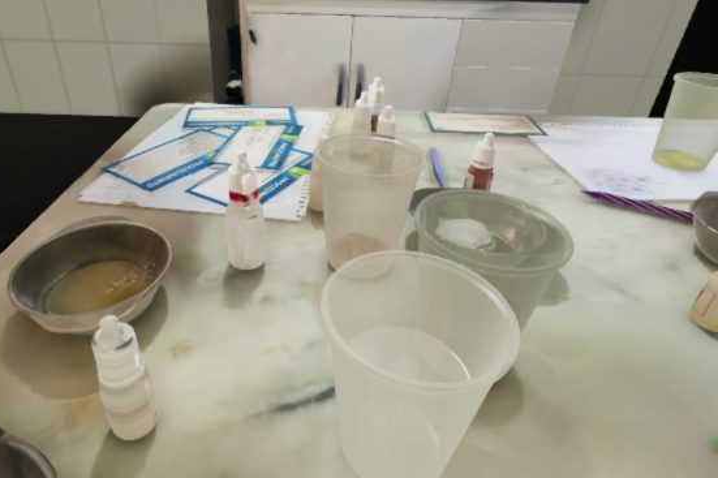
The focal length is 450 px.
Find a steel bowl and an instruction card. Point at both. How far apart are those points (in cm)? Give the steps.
Steel bowl: at (97, 259), depth ≈ 30.9 cm
Instruction card: at (498, 124), depth ≈ 57.4 cm
Gap in the image plane ≈ 42.0 cm
Depth gap = 57.4 - 30.9 = 26.5 cm
Distance = sqrt(gap in the image plane^2 + depth gap^2) = sqrt(42.0^2 + 26.5^2) = 49.7 cm
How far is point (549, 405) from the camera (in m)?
0.226
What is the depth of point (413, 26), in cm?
162.6
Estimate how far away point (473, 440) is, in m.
0.209
